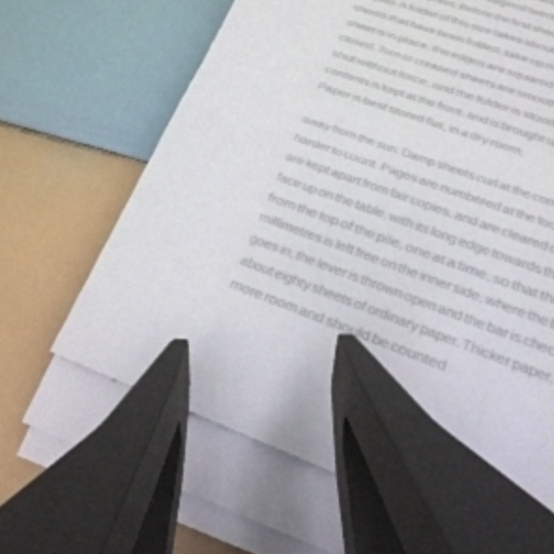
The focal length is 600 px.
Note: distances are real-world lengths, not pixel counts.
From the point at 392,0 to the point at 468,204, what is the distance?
0.237 feet

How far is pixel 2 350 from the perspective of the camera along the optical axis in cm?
15.4

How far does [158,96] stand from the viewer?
18.1 cm

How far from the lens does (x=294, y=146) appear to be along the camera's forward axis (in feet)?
0.530

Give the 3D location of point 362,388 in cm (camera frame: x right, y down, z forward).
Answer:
(1.2, 1.6, 8.9)

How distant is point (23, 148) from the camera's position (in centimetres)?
17.4

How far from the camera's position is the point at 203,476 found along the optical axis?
0.141 meters

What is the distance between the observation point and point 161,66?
0.185 meters

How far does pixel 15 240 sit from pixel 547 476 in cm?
14.5

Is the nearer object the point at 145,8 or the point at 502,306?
the point at 502,306

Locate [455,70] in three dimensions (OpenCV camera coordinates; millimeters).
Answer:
(52, -61, 172)

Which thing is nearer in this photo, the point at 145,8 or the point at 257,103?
the point at 257,103

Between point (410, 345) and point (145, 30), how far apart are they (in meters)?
0.129

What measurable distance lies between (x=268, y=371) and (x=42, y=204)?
0.267 ft

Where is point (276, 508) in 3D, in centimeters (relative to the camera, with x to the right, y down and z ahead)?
(0.0, 5.1, 13.9)

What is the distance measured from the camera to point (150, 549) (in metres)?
0.096

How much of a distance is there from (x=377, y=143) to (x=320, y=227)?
0.097 feet

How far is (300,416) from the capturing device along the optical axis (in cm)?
14.2

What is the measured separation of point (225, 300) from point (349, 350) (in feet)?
0.178

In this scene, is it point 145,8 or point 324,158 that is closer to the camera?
point 324,158

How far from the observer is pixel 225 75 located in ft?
0.555
